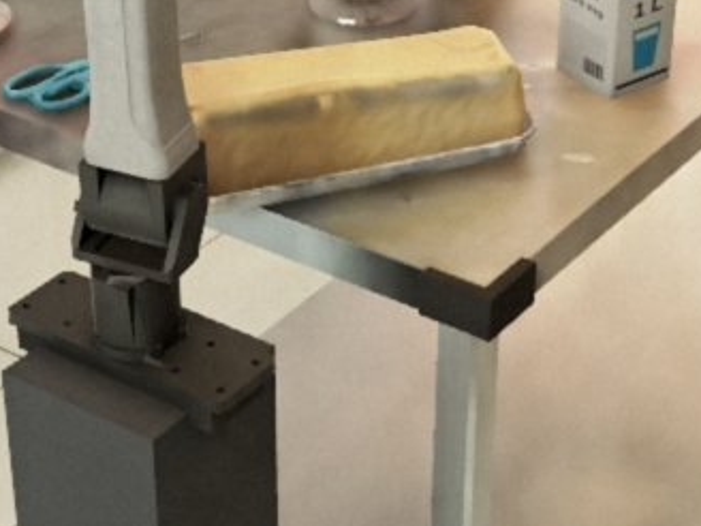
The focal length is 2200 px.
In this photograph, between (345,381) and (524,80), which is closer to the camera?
(524,80)

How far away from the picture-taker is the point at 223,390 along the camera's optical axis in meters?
1.518

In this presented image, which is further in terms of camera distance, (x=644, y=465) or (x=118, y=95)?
(x=644, y=465)

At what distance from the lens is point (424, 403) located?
2.594 m

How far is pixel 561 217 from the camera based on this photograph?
174.6cm

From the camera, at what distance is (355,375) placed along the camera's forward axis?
2.641m

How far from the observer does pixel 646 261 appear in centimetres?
285.4

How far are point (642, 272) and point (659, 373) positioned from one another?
221 millimetres

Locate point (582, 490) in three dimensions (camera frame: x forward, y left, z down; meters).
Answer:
(2.458, -0.259, 0.254)

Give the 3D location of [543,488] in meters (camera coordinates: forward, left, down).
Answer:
(2.461, -0.216, 0.252)

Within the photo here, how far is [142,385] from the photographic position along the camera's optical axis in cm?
154.7

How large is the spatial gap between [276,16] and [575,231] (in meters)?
0.435

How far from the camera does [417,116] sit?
1782 mm

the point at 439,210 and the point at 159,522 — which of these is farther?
the point at 439,210

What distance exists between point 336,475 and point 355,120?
0.800 meters

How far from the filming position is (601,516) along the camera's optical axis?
242.0cm

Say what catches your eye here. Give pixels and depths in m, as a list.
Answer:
- light blue scissors [71,78]: 1.921 m
- rectangular metal tray [317,189]: 1.761 m

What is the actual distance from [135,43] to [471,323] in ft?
1.251
